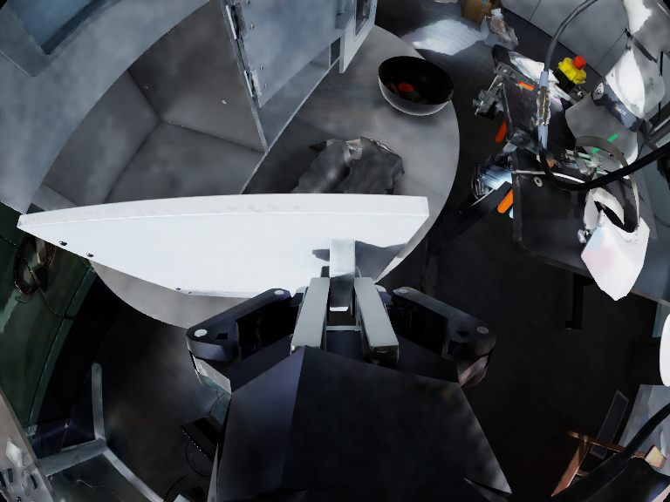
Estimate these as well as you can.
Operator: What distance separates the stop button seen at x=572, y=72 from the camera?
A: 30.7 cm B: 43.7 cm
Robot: B
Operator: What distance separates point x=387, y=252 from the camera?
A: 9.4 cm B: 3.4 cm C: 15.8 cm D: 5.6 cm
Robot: C
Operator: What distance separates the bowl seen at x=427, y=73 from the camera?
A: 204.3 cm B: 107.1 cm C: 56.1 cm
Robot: C
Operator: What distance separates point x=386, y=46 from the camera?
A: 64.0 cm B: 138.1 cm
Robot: A
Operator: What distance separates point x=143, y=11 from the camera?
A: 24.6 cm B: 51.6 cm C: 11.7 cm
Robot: C
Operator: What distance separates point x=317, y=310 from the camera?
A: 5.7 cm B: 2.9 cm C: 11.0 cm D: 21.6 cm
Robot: C
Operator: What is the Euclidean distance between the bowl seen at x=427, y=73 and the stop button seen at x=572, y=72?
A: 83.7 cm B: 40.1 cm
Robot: B
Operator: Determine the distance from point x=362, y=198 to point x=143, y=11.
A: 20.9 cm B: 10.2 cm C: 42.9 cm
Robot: A
